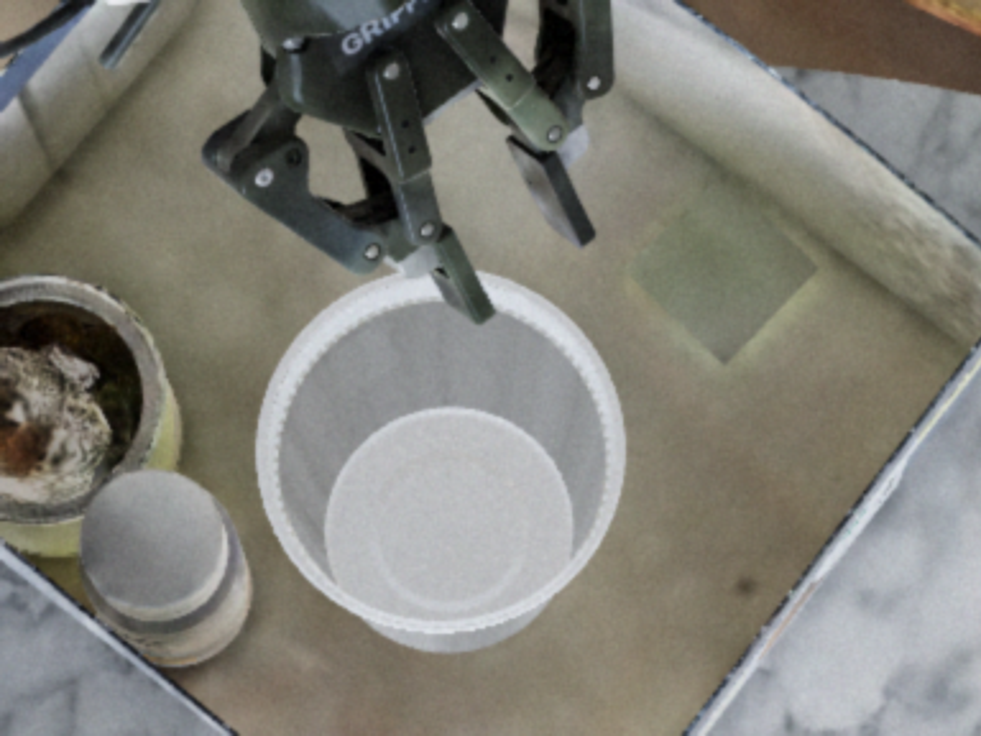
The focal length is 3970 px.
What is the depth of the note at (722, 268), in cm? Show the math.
Real size ≈ 4.9 cm
Edge pixels: (674, 316), (771, 220)
Apparent size = sqrt((771 - 674)^2 + (316 - 220)^2) = 136 px
Distance from the camera = focal length * real size / apparent size = 3970 * 4.9 / 136 = 143.0 cm
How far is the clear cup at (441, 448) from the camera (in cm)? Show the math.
Real size ≈ 11.5 cm
Edge pixels: (314, 584), (566, 317)
Apparent size = sqrt((566 - 314)^2 + (584 - 317)^2) = 367 px
Distance from the camera = focal length * real size / apparent size = 3970 * 11.5 / 367 = 124.4 cm
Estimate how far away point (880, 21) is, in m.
2.21
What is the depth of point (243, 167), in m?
1.13
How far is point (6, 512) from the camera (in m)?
1.31
